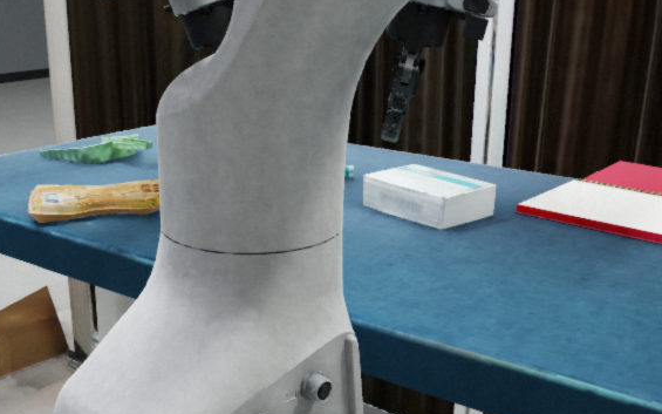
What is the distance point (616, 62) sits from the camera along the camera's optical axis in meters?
1.410

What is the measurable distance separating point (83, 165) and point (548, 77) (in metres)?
0.795

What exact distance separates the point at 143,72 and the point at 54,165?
697mm

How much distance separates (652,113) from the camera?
55.98 inches

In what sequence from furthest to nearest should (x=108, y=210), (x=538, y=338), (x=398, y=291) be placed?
1. (x=108, y=210)
2. (x=398, y=291)
3. (x=538, y=338)

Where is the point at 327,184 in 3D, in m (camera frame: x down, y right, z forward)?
(-0.012, -0.002, 0.462)

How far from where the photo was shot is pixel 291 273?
0.459 metres

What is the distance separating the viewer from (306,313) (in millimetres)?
469

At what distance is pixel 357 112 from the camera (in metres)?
1.641

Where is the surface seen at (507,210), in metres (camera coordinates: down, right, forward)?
(0.004, 0.222, 1.036)

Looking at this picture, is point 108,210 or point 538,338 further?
point 108,210

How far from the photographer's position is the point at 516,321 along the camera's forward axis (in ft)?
2.337

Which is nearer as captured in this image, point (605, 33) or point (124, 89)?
point (605, 33)

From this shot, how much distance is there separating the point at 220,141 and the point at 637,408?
14.55 inches

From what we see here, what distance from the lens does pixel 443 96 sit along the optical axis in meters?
1.527

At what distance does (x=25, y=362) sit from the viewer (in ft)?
7.124

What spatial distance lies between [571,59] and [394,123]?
53.8 centimetres
